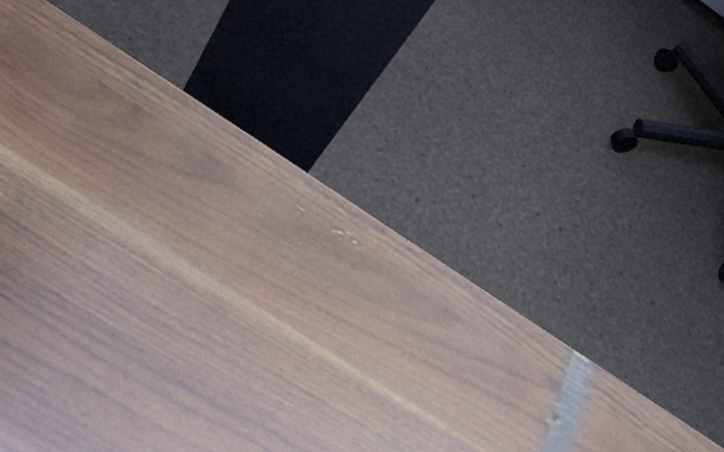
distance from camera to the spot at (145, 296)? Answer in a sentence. The spot at (145, 296) sits about 56 centimetres away.
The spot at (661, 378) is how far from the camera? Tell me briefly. 200 centimetres or so.
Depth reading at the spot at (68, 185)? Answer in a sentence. It's roughly 57 centimetres from the lens.
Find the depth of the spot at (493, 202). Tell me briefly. Around 204 centimetres.
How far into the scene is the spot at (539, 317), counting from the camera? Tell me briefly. Roughly 193 centimetres from the viewpoint.
